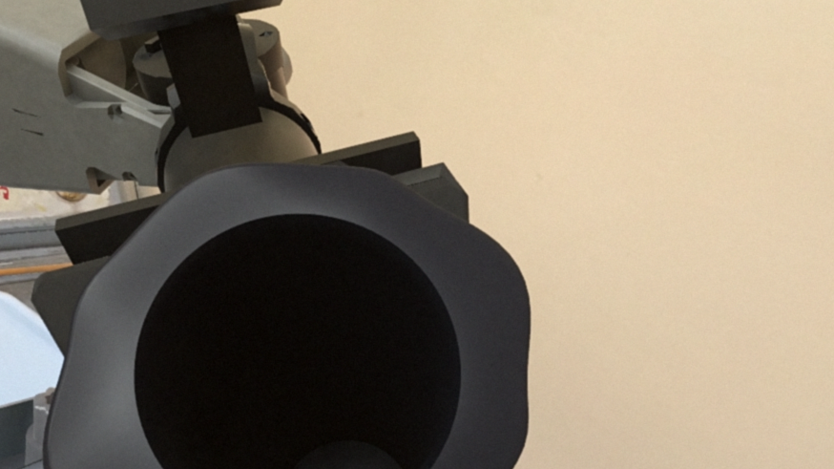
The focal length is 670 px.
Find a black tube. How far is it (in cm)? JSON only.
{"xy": [271, 353], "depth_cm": 9.7}
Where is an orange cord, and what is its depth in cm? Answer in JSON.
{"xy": [31, 269], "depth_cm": 93.1}
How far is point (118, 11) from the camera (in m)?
0.139
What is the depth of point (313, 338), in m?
0.098
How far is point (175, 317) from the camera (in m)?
0.071
